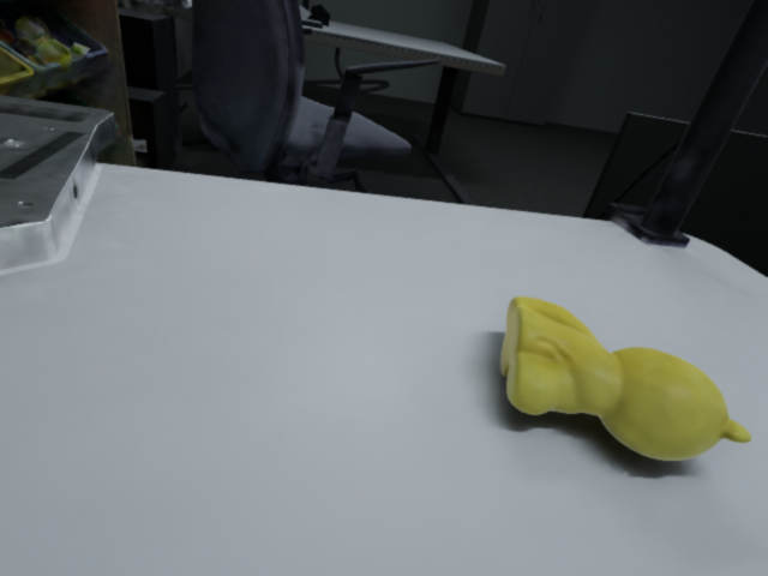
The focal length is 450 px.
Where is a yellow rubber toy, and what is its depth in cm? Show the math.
Pixel: (571, 381)
Edge pixels: (608, 431), (639, 346)
Span in the image = sqrt((639 - 608)^2 + (431 - 346)^2) = 90 px
Real span ≈ 3.6 cm
Distance = focal length * real span / span in the image = 450 * 3.6 / 90 = 18.0 cm
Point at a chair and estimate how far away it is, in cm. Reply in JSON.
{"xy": [226, 57], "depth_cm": 112.9}
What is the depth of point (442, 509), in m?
0.147
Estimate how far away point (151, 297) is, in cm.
21.4
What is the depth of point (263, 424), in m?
0.163
